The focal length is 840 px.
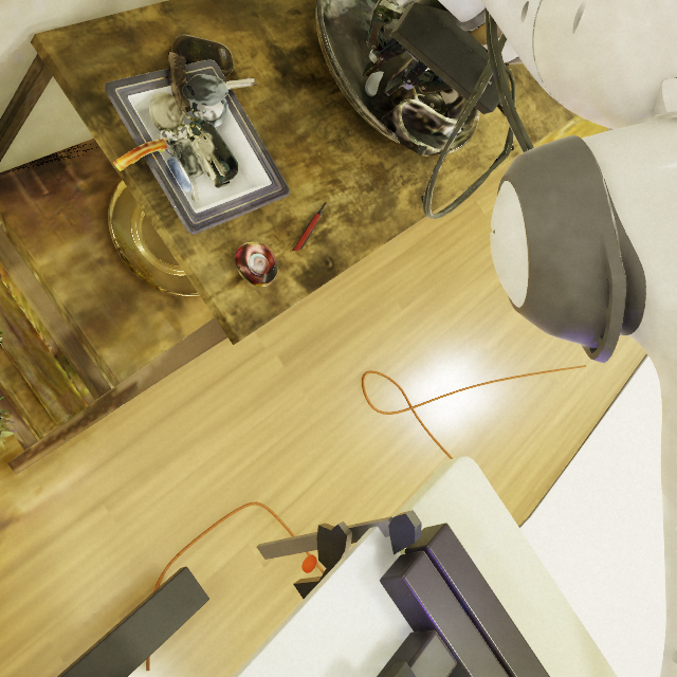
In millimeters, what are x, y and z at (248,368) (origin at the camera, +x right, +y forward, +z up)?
(-187, 1739, -62)

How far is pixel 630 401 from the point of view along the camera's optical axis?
2513 mm

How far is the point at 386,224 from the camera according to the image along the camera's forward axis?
39.40 inches

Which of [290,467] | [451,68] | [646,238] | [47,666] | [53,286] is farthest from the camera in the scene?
[290,467]

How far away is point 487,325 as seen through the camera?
7.356 feet

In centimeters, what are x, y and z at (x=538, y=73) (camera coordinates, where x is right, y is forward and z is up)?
(12.7, 53.5, 16.9)

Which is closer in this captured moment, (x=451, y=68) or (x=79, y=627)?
(x=451, y=68)

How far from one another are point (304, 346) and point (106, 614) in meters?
0.698

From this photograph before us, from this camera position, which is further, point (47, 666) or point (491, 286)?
point (491, 286)

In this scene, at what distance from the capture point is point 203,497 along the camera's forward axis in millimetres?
1584

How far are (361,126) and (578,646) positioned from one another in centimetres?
66.0

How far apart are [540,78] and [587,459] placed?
191.0 centimetres

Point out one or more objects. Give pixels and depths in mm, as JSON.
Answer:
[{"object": "oblong remote fob", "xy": [225, 159], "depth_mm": 857}, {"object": "key", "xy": [216, 88], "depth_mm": 853}, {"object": "small red ornament", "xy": [260, 270], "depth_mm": 827}]

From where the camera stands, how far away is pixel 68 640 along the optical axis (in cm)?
135.9

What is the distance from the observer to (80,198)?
3.772 ft

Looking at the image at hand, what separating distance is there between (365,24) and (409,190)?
0.230 m

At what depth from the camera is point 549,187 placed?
1.344 feet

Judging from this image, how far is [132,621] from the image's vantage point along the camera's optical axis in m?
1.359
